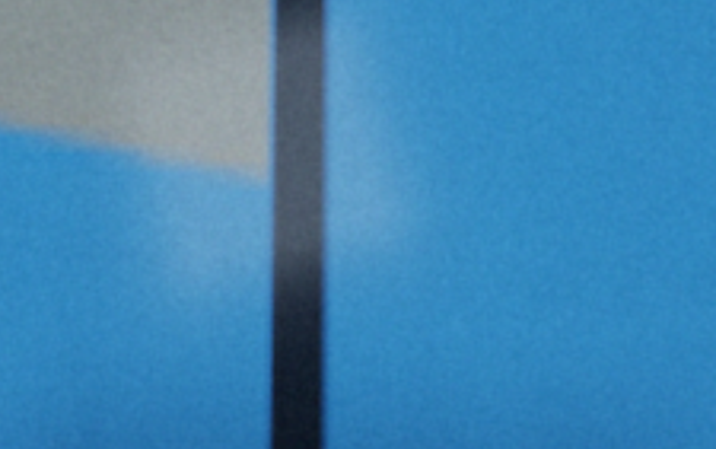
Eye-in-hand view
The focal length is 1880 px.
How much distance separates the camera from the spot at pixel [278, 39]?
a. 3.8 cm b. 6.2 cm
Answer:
b
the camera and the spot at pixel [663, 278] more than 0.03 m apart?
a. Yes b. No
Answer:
a
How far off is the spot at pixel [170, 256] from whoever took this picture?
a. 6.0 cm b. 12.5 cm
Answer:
a
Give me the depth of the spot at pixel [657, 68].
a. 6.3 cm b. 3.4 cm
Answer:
a
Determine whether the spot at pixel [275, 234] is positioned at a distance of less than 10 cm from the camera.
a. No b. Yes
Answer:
b
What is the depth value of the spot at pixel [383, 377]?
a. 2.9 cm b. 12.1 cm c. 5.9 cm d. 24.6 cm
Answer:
c
